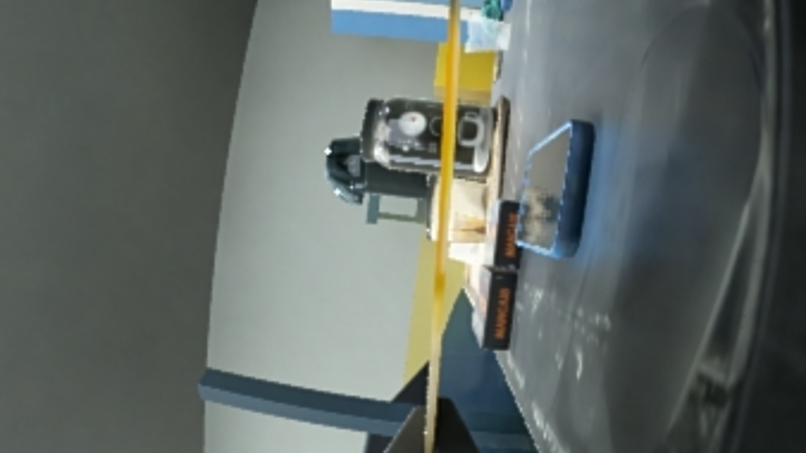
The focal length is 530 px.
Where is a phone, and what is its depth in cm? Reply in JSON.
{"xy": [568, 153], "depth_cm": 28.2}
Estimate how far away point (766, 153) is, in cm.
11.2
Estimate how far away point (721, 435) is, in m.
0.106
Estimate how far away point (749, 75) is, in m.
0.124
